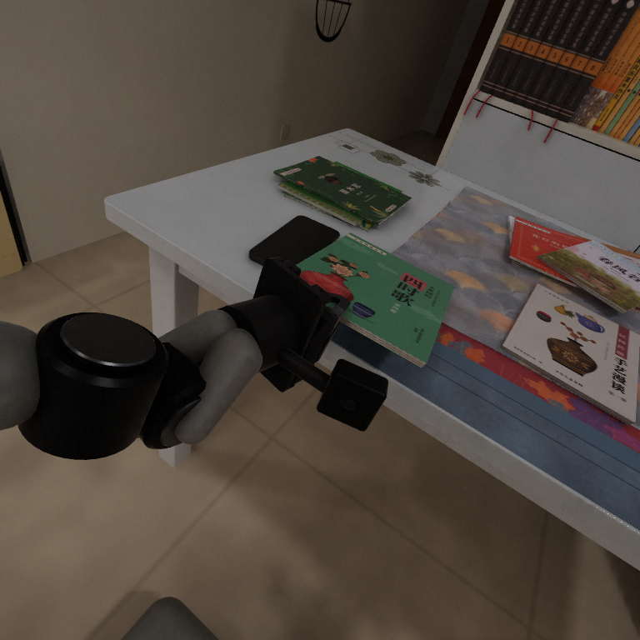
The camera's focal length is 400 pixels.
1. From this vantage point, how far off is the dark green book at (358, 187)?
Depth: 31.5 in.
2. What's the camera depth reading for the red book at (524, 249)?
It's 30.0 in away.
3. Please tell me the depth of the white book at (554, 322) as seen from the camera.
I'd estimate 23.8 in.
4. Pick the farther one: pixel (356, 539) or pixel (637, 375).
That would be pixel (356, 539).
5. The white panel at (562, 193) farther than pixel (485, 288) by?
Around 12.5 in deeper.
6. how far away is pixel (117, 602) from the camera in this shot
The depth is 32.7 in.
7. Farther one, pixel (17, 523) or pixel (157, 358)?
Pixel (17, 523) is further away.
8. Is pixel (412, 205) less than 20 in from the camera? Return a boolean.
False
